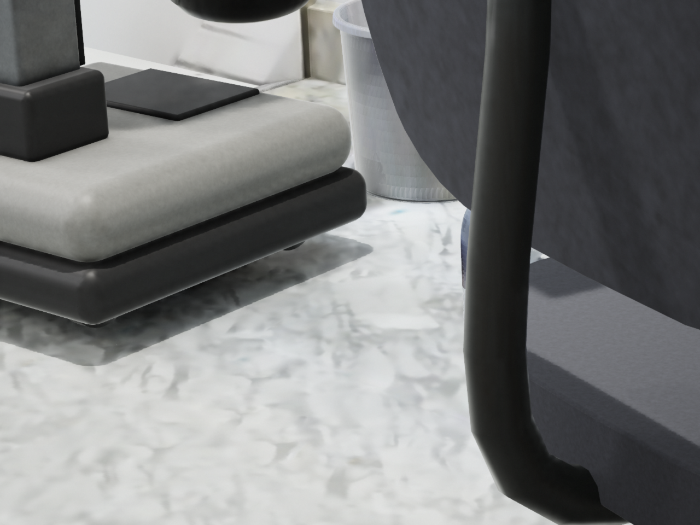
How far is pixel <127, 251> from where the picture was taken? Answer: Around 2.89 m.
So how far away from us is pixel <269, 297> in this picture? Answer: Maybe 3.06 m.
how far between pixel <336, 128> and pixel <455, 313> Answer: Around 0.30 m, point to point.
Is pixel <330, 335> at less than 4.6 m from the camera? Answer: Yes
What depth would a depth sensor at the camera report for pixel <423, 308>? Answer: 2.99 m, roughly.
